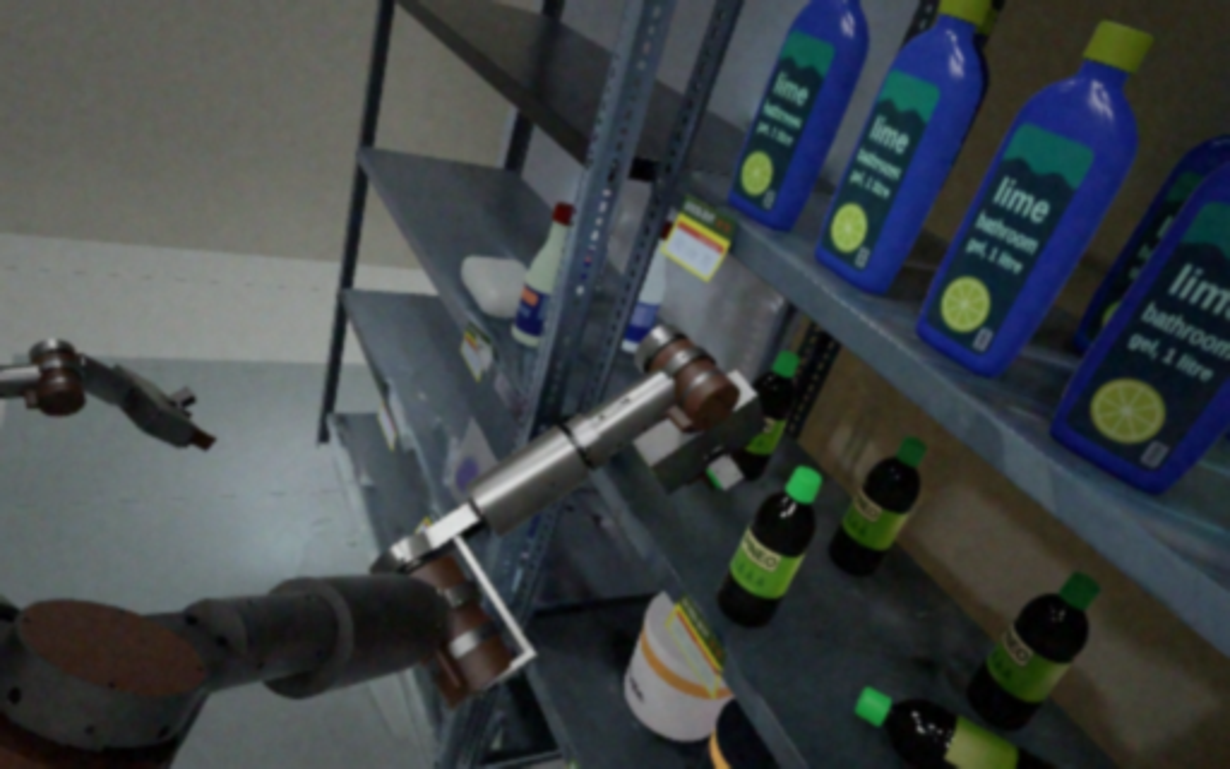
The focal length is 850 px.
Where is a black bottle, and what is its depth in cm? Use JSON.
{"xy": [854, 544], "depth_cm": 105.8}
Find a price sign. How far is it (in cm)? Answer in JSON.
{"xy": [700, 253], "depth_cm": 90.9}
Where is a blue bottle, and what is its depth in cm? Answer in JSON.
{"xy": [916, 133], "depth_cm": 73.7}
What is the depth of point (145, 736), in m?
0.361
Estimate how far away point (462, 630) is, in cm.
69.4
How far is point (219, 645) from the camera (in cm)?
43.2
